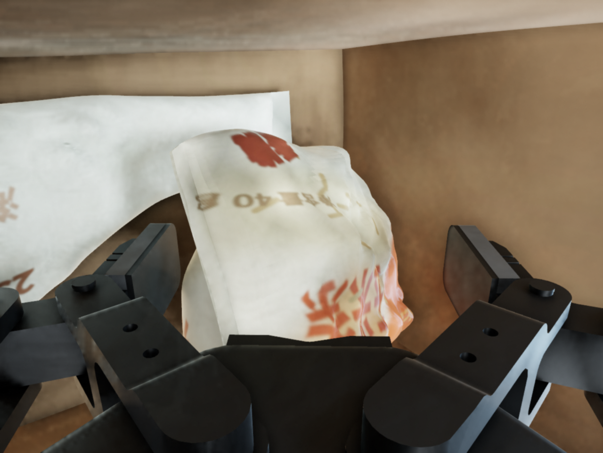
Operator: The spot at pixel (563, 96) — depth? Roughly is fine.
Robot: 13 cm
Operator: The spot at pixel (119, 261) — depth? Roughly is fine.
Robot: 12 cm
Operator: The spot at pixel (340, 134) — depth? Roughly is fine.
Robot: 21 cm
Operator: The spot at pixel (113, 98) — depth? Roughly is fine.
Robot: 14 cm
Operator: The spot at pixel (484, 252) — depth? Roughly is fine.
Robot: 12 cm
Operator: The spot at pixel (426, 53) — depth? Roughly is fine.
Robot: 16 cm
